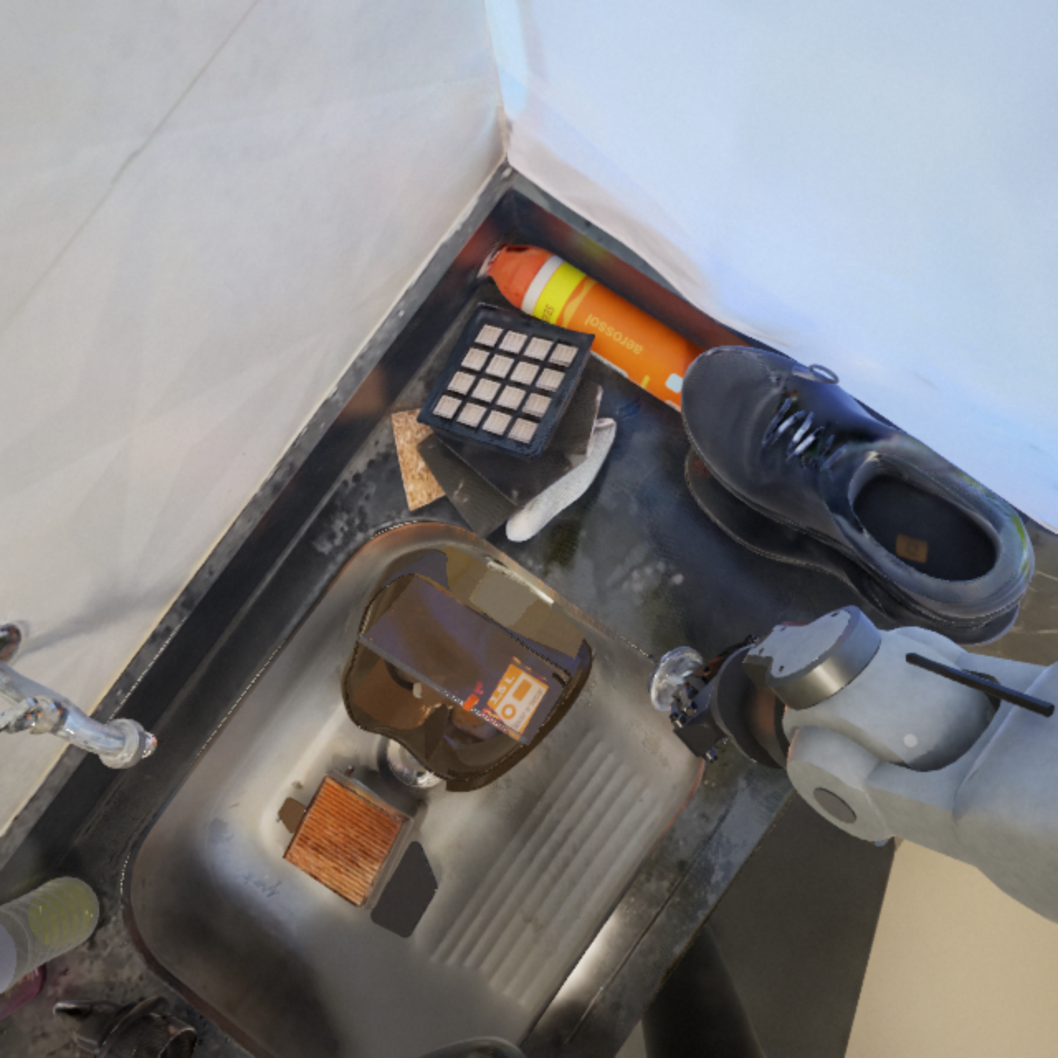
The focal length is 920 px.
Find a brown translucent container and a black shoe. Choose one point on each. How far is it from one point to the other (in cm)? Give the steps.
Brown translucent container: pixel (500, 624), depth ≈ 99.1 cm
Black shoe: pixel (729, 400), depth ≈ 69.7 cm
Gap in the image plane ≈ 27.1 cm
Depth gap = 99.1 − 69.7 = 29.4 cm
Distance = √(gap in the image plane² + depth gap²) = √(27.1² + 29.4²) = 40.0 cm
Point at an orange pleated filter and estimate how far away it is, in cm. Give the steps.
Position in the image: (344, 827)
Opposite edges: (308, 805), (434, 893)
Span in pixels = √((434 − 308)² + (893 − 805)²) = 154 px
Physical span ≈ 16.8 cm
Depth = focal length × physical span / span in pixels = 920 × 16.8 / 154 = 100.4 cm
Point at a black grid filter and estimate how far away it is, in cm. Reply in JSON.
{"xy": [491, 402], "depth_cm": 79.2}
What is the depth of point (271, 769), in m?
1.047
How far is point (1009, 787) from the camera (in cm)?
34.2
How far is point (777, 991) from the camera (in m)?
1.382
